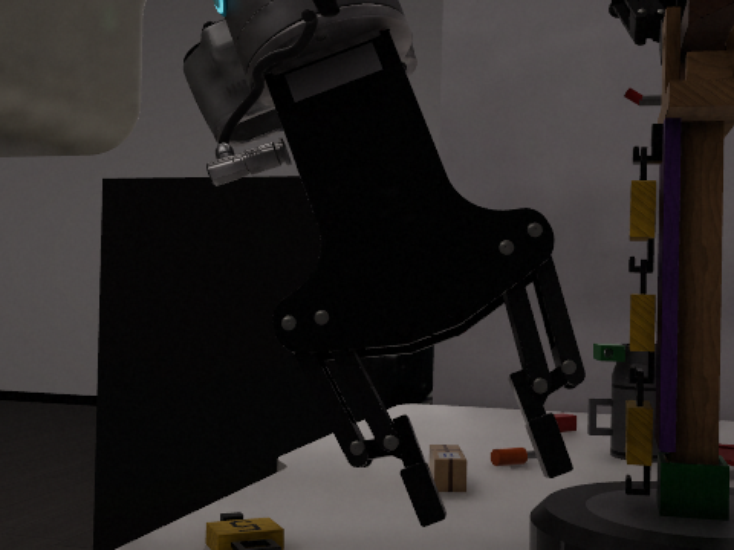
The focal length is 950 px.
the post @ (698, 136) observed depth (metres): 0.464
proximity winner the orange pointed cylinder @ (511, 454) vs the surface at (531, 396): surface at (531, 396)
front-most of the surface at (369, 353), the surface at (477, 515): surface at (369, 353)
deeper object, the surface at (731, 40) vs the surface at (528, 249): surface at (731, 40)
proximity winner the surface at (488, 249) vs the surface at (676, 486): surface at (488, 249)
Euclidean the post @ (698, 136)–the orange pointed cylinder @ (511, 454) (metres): 0.375
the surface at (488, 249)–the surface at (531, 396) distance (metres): 0.046
